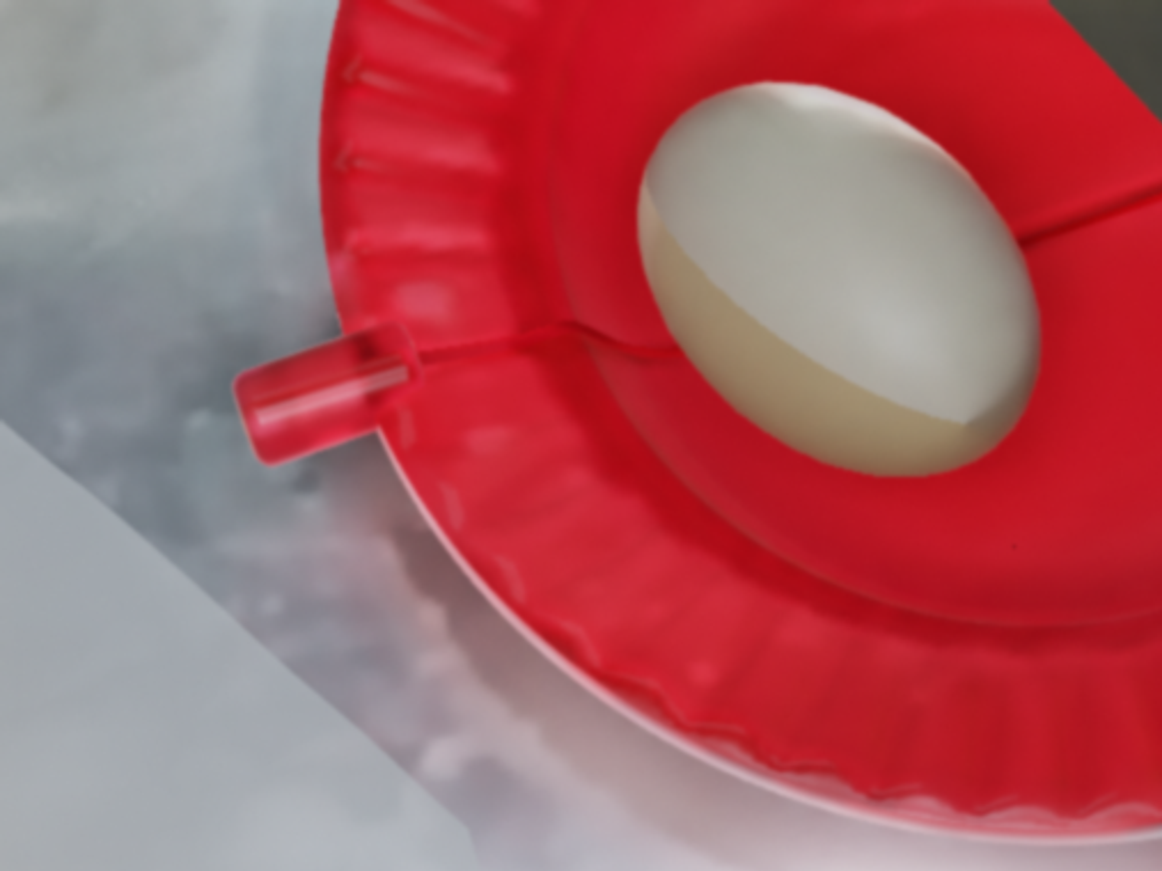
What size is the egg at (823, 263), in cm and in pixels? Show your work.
Real size ≈ 5.4 cm
Endpoints: (678, 118), (1001, 441)
Apparent size = √((1001 - 678)² + (441 - 118)²) = 457 px
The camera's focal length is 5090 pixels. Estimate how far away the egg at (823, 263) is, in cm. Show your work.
Distance from the camera = focal length · real size / apparent size = 5090 · 5.4 / 457 = 60.1 cm
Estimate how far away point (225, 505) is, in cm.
61.3
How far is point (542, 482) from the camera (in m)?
0.579
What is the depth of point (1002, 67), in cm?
62.9
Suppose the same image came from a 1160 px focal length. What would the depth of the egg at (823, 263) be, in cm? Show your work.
Distance from the camera = focal length · real size / apparent size = 1160 · 5.4 / 457 = 13.7 cm
